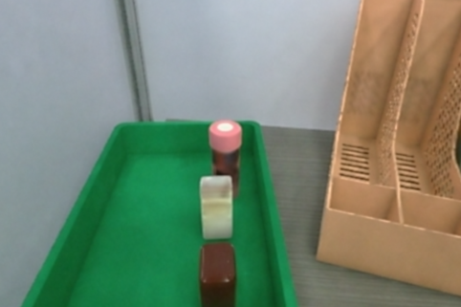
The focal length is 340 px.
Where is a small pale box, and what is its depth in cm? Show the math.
Pixel: (222, 224)
Edges: (200, 207), (232, 207)
Apparent size = 232 - 200 = 32 px
Real size ≈ 3.9 cm
Distance from the camera = focal length * real size / apparent size = 340 * 3.9 / 32 = 41.4 cm
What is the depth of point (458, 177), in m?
0.436
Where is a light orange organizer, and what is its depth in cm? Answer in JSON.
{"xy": [403, 232], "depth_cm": 36.7}
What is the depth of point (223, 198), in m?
0.407
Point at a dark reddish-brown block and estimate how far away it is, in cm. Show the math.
Pixel: (212, 290)
Edges: (198, 282), (236, 282)
Apparent size = 236 - 198 = 38 px
Real size ≈ 3.7 cm
Distance from the camera = focal length * real size / apparent size = 340 * 3.7 / 38 = 33.1 cm
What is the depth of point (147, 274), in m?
0.399
